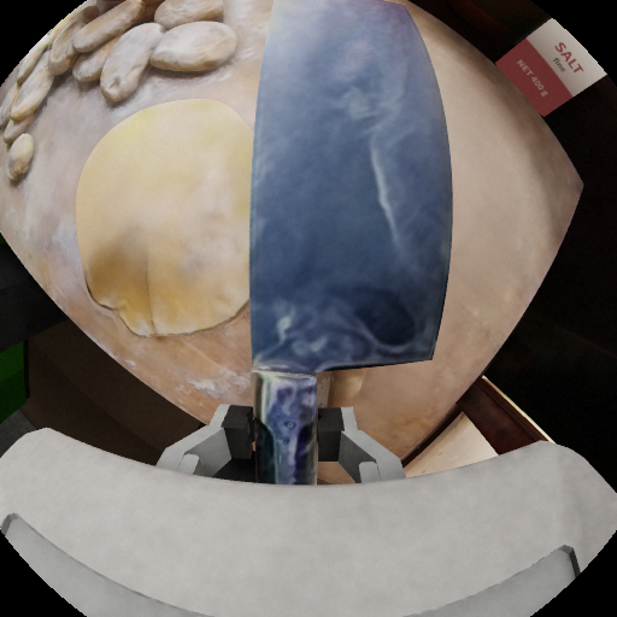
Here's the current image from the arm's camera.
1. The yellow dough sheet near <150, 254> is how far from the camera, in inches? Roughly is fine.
It's about 7 inches away.
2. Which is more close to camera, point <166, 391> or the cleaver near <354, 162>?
The closer one is the cleaver near <354, 162>.
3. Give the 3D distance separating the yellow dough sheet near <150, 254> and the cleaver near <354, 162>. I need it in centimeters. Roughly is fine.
Estimated: 16 centimeters.
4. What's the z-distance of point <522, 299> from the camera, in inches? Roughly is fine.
Its depth is about 7 inches.
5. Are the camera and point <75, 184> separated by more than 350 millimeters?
No.
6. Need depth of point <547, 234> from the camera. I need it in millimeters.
About 168 millimeters from the camera.
